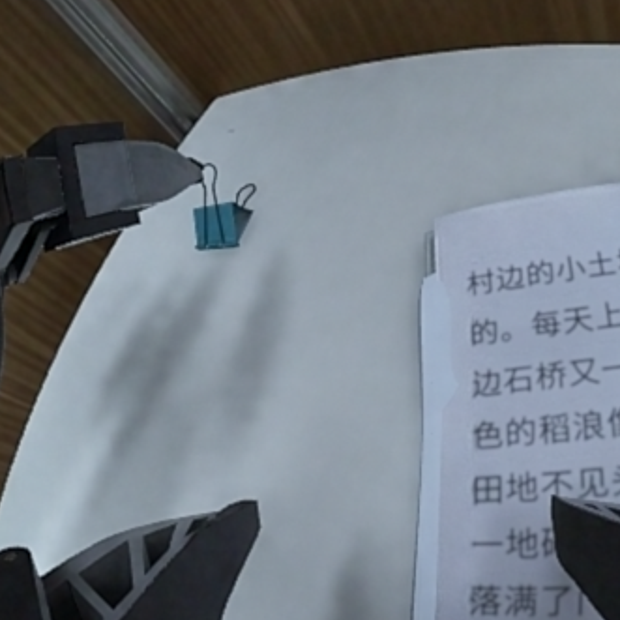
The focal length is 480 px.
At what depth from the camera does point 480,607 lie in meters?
0.129

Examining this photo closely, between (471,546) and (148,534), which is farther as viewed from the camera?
(471,546)

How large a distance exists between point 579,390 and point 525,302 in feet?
0.133

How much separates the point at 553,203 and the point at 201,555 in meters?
0.176

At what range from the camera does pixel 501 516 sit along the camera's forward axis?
0.141m

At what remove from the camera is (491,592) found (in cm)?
13.0

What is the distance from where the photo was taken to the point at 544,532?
0.130 m

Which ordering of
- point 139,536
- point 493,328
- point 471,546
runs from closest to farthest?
point 139,536
point 471,546
point 493,328

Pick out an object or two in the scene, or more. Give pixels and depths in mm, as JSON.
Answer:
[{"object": "teal binder clip", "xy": [218, 231], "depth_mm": 311}, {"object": "white printed paper document", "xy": [422, 615], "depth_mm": 138}]

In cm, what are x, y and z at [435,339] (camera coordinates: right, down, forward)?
(5.0, 1.2, 18.5)

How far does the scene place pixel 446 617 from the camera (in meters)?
0.133

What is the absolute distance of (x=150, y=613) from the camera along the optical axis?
0.063m

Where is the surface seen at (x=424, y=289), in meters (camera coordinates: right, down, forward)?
(0.048, -0.009, 0.195)

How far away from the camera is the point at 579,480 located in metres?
0.131

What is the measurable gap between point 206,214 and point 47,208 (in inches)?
7.53

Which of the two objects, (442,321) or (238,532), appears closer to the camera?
(238,532)

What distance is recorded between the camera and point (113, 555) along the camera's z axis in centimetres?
7.7
